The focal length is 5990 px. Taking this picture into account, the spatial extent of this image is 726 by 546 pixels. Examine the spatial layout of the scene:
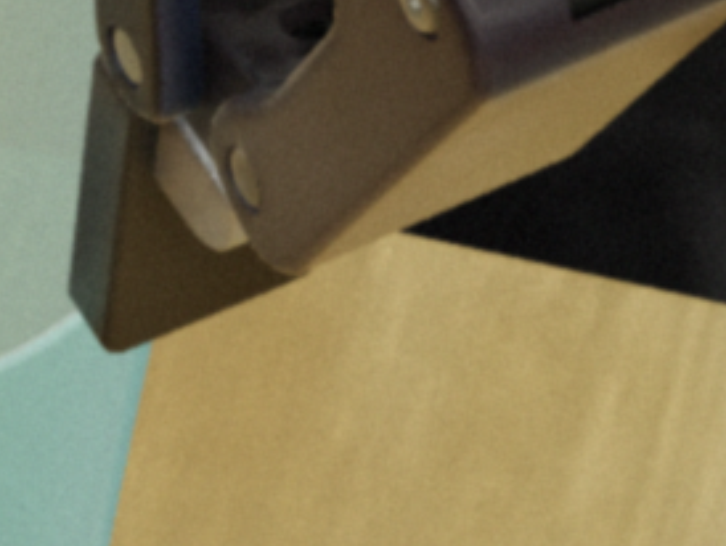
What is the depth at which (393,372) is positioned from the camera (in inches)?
25.89

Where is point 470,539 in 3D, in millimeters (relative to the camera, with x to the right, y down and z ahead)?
(12, 29, 643)

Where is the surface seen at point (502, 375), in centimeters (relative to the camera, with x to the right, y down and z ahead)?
(1.5, 1.1, 65.8)

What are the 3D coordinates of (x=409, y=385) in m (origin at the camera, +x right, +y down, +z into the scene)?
(0.005, 0.012, 0.656)

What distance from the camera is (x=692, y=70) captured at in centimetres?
166.6

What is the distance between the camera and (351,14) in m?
0.430

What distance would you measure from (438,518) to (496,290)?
0.108 ft

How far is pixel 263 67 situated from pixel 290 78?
0.063ft

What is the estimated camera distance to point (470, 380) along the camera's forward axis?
2.157 ft

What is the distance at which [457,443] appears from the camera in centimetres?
65.1

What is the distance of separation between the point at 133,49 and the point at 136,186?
0.069 feet

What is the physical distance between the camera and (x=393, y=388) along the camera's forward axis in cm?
65.6

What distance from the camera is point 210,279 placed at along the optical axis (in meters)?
0.511

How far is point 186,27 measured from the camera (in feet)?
1.536

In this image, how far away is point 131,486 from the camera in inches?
25.42
